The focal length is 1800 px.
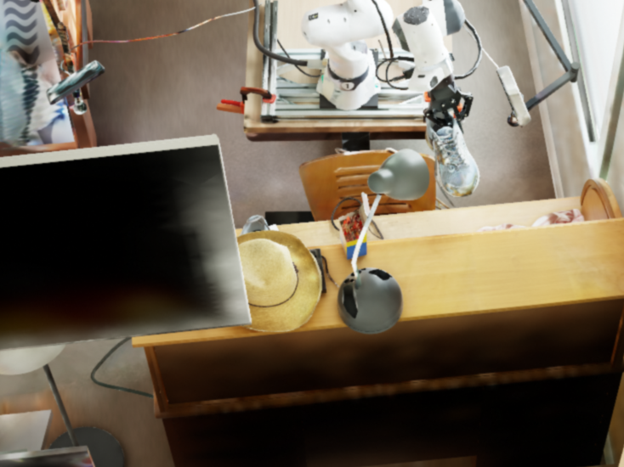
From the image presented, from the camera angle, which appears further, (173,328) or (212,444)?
(212,444)

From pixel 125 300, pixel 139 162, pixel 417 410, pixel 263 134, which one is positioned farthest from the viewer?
pixel 263 134

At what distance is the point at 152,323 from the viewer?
4285 millimetres

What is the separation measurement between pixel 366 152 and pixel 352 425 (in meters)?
0.78

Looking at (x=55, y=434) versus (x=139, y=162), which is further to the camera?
(x=55, y=434)

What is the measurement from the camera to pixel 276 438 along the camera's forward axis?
5.05 meters

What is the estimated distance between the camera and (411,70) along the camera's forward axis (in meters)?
4.60

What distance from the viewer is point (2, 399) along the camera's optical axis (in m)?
5.66

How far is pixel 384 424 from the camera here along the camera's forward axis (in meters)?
5.03

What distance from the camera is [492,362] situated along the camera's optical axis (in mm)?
4782

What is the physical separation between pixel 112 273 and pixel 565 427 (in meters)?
1.68

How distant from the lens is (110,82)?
6.25 metres

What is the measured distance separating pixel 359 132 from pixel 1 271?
157.2 cm

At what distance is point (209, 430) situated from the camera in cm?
496.2

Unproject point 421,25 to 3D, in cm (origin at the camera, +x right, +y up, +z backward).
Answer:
(26.8, 51.2, -443.0)

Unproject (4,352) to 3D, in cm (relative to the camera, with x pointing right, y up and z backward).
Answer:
(-75.3, -29.3, -442.2)

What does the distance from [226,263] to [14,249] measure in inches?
18.76
